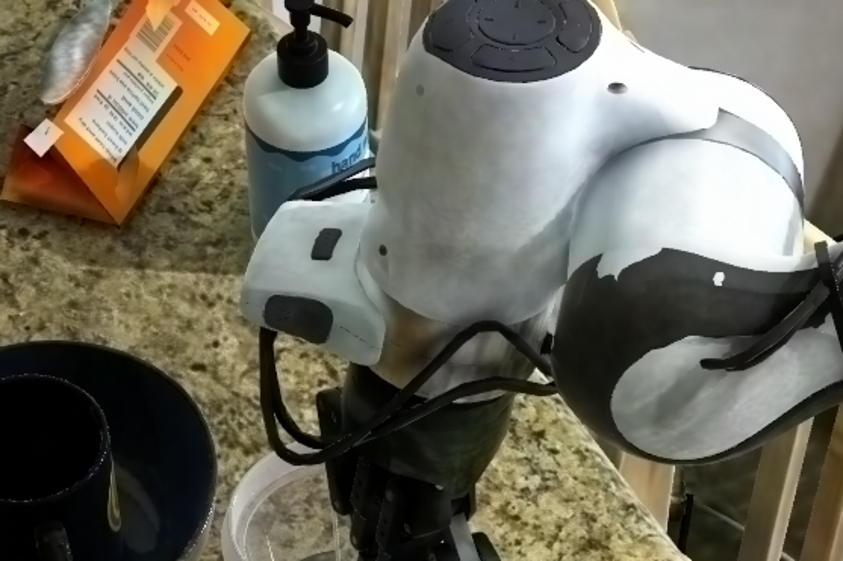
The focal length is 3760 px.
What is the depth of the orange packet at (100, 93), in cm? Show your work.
True size ≈ 8.9 cm
Edge pixels: (47, 57), (176, 146)
Size in pixels = √((176 - 47)² + (146 - 57)²) = 157 px
Depth = focal length × true size / size in pixels = 3760 × 8.9 / 157 = 213.1 cm
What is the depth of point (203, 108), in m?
2.179
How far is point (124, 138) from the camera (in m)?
2.134
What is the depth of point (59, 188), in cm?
212.1
